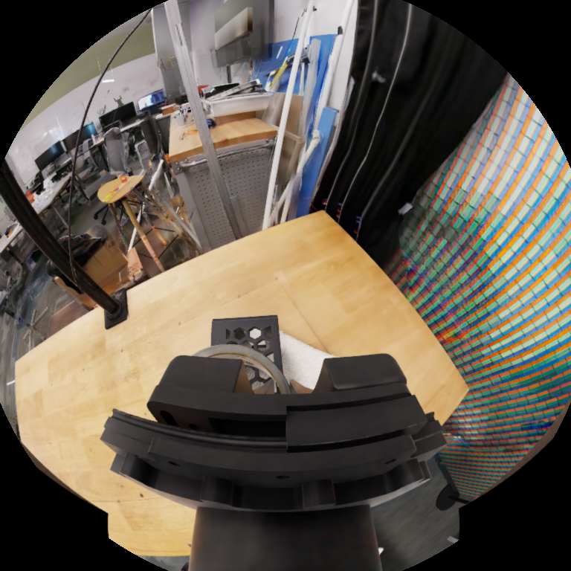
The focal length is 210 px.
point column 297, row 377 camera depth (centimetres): 32.7
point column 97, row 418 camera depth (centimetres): 25.2
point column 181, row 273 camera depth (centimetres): 44.9
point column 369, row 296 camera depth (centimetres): 42.4
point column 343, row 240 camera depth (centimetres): 51.0
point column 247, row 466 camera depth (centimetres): 2.5
